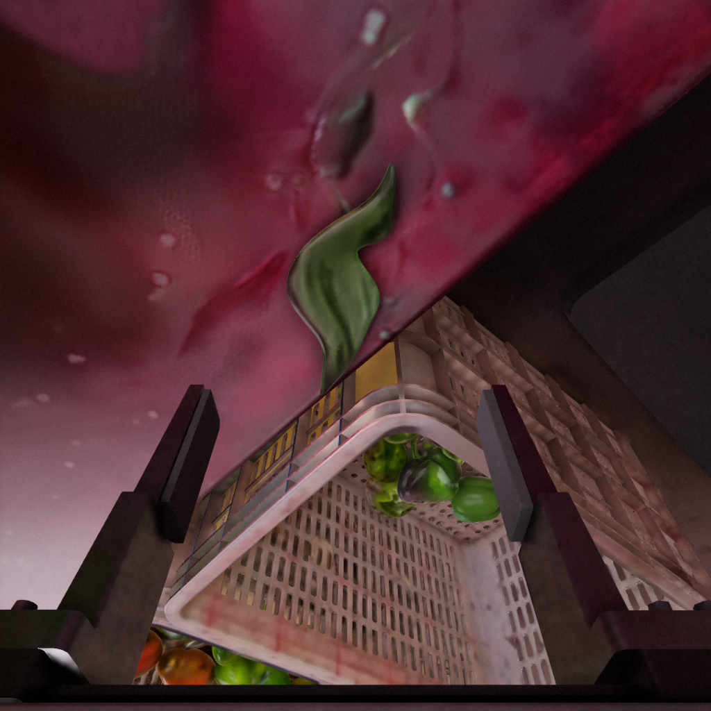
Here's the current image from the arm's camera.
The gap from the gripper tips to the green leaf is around 4.8 cm.
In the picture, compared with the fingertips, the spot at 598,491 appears lower.
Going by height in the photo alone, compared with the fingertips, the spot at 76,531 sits lower.
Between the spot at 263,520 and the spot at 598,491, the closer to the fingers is the spot at 263,520.
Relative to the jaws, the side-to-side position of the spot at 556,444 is 19.5 cm to the right.
